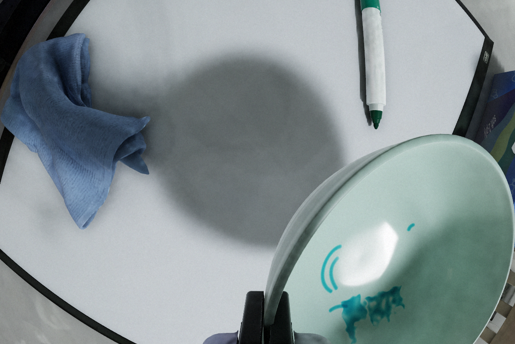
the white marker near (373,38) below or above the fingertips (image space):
above
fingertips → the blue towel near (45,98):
7.9 in
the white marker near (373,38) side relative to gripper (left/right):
right
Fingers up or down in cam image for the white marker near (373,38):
up
